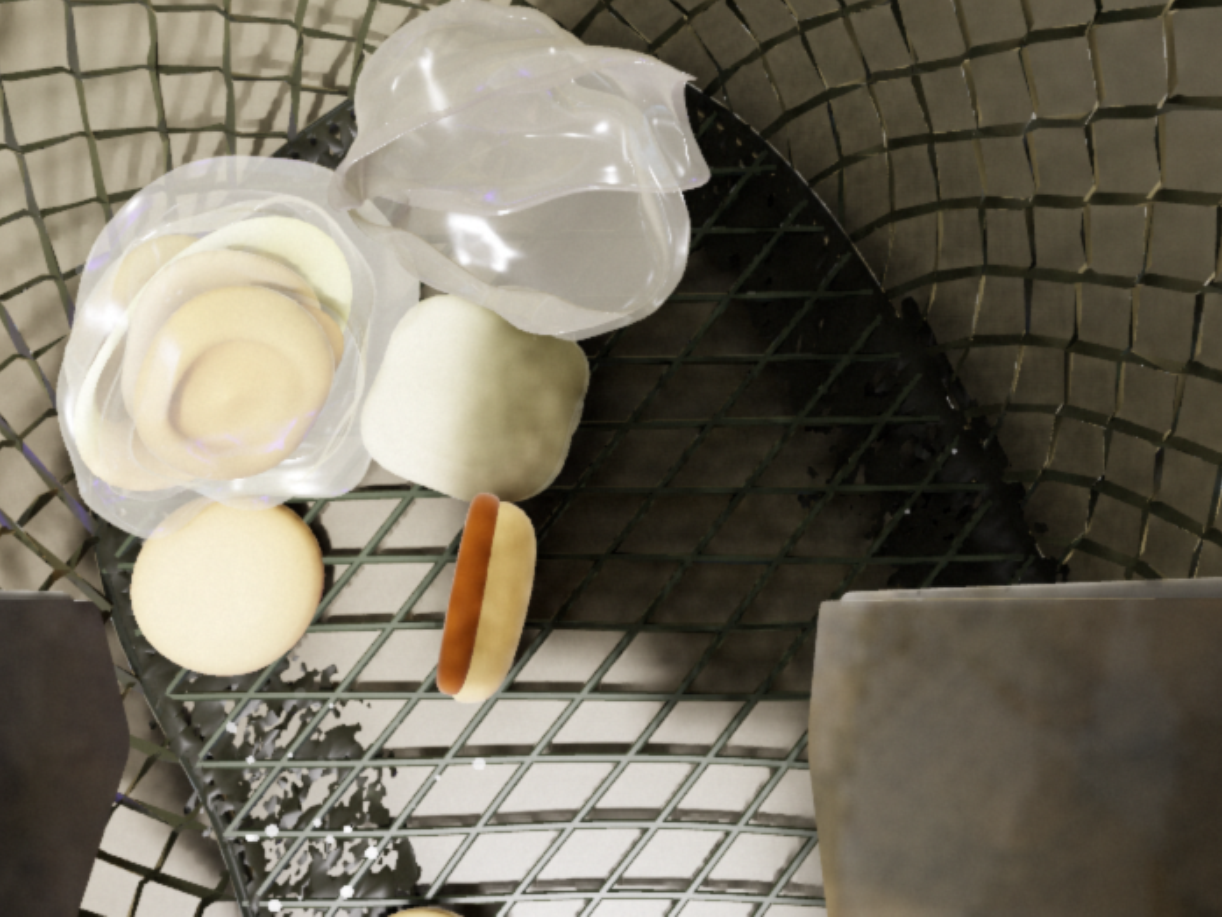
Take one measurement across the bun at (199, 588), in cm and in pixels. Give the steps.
Physical span: about 2.5 cm
Edge pixels: (131, 588), (323, 588)
Span in pixels = 323 - 131 = 192 px
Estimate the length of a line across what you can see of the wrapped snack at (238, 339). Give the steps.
Physical span: about 4.2 cm
Edge pixels: (213, 502), (267, 158)
Span in pixels = sqrt((267 - 213)^2 + (502 - 158)^2) = 348 px
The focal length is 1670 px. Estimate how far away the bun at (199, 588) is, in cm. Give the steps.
Distance = focal length * physical span / span in pixels = 1670 * 2.5 / 192 = 21.7 cm
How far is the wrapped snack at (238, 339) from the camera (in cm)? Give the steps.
Distance = focal length * physical span / span in pixels = 1670 * 4.2 / 348 = 20.2 cm
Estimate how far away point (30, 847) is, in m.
0.082
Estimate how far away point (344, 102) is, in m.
0.227
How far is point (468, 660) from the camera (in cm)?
19.4
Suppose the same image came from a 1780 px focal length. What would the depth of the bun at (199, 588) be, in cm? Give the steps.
Distance = focal length * physical span / span in pixels = 1780 * 2.5 / 192 = 23.2 cm
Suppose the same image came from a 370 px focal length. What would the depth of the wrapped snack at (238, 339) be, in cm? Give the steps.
Distance = focal length * physical span / span in pixels = 370 * 4.2 / 348 = 4.5 cm
